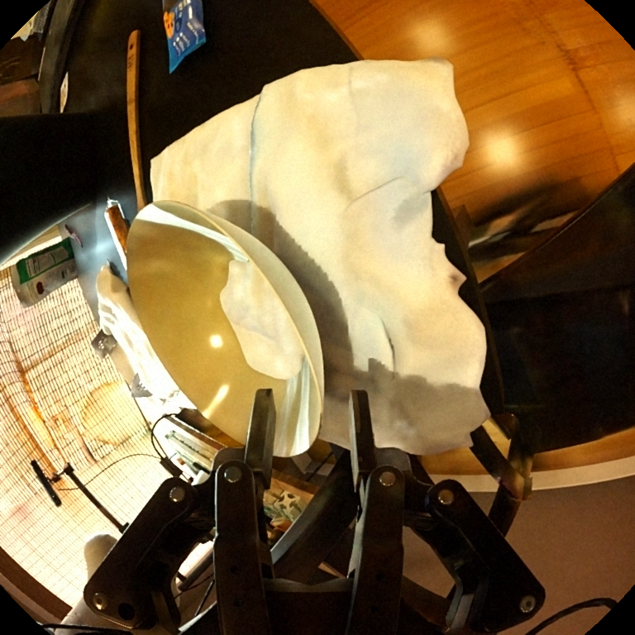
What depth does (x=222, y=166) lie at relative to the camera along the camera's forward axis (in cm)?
15.7

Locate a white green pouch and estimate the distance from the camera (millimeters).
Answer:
(54, 264), 532 millimeters

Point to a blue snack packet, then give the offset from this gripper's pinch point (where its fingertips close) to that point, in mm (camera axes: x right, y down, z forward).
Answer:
[184,25], offset (-98, -258, -4)

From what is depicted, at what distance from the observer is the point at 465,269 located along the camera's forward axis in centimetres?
13.3

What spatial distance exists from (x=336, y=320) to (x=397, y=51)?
93.8cm

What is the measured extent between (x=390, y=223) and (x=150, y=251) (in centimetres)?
14.9

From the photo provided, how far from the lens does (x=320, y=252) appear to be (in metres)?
0.129

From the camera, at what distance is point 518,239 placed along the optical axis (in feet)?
2.222

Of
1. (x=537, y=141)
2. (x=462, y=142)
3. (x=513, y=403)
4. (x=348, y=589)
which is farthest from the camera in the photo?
(x=537, y=141)

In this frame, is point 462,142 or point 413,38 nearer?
point 462,142

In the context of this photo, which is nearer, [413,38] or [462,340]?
[462,340]

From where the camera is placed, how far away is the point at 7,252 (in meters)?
0.228

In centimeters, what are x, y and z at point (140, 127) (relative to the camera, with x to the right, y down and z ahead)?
(-18.4, -19.8, 21.2)

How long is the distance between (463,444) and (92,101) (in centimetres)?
59.9

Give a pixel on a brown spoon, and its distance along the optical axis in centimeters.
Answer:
(132, 54), 15.8 centimeters

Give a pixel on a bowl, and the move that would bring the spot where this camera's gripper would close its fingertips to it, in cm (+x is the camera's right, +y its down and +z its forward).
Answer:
(188,311), offset (-9.8, -4.2, 8.6)

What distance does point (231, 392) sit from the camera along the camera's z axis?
209mm

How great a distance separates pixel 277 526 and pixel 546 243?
660 millimetres

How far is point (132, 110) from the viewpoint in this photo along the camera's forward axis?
0.195 meters

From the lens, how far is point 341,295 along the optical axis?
138mm

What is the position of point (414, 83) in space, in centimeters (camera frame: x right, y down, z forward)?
(3.7, -8.9, 7.9)
